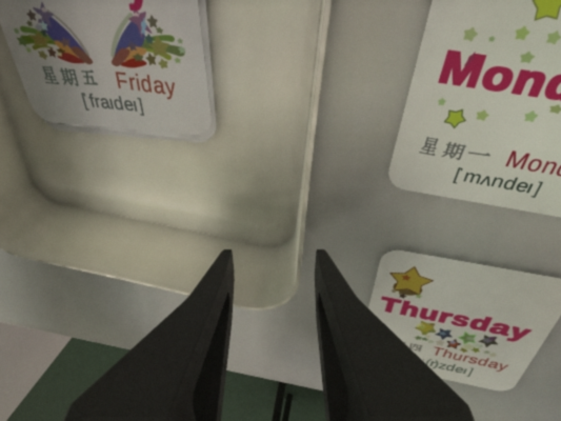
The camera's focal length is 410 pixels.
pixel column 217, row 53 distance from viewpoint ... 18.1 cm.
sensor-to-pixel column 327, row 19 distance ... 12.7 cm.
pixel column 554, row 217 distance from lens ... 19.4 cm.
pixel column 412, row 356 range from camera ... 8.9 cm.
